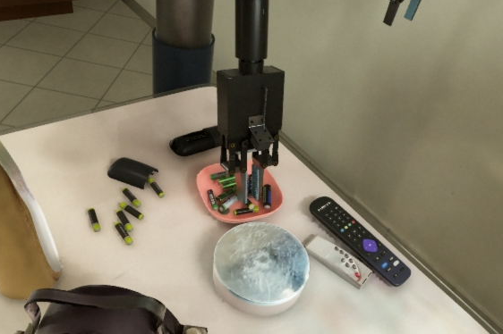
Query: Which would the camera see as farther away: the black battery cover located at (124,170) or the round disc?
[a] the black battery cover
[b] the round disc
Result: a
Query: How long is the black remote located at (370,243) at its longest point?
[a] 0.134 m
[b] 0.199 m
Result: b
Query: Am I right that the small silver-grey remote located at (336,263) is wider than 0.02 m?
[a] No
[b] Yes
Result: b
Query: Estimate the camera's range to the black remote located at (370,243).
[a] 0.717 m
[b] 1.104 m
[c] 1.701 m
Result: a
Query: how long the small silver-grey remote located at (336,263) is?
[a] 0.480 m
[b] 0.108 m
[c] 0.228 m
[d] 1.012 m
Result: b
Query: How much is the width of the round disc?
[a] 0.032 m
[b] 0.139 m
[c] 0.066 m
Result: b
